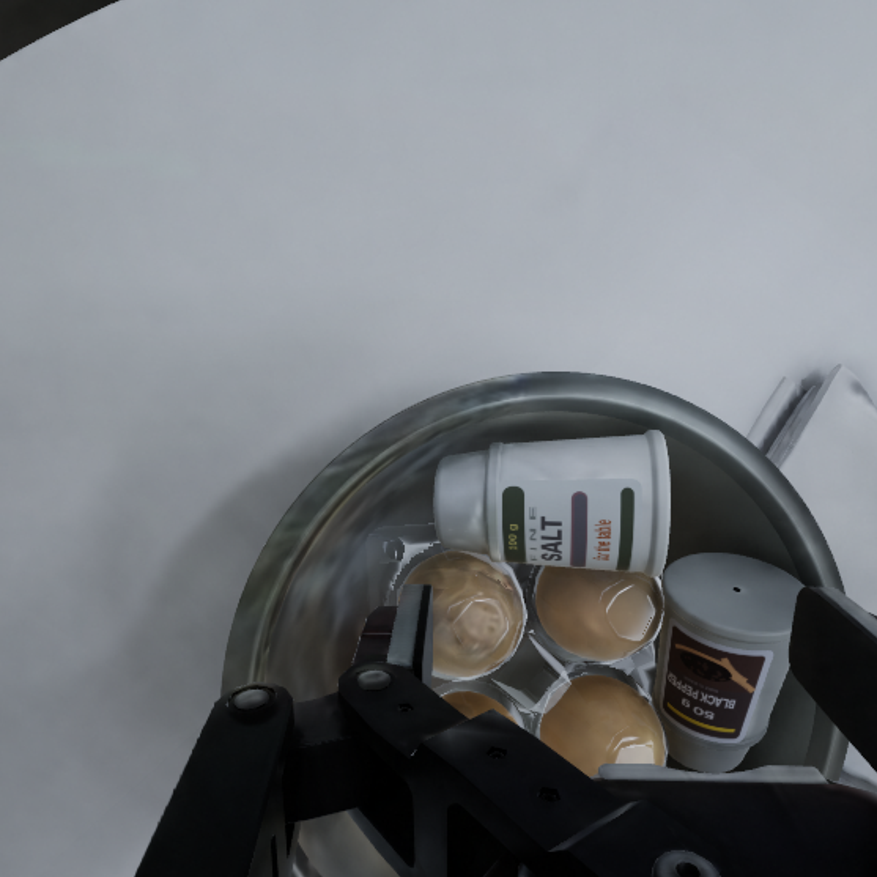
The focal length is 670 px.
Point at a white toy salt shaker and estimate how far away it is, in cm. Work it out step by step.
Pixel: (621, 498)
Edge pixels: (432, 503), (670, 503)
Apparent size = 670 - 432 = 238 px
True size: about 6.8 cm
Distance from the camera = focal length * true size / apparent size = 670 * 6.8 / 238 = 19.1 cm
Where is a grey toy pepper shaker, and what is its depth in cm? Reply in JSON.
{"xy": [748, 646], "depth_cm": 19.5}
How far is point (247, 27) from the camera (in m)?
0.249
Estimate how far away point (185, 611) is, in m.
0.262
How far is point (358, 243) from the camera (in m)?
0.260
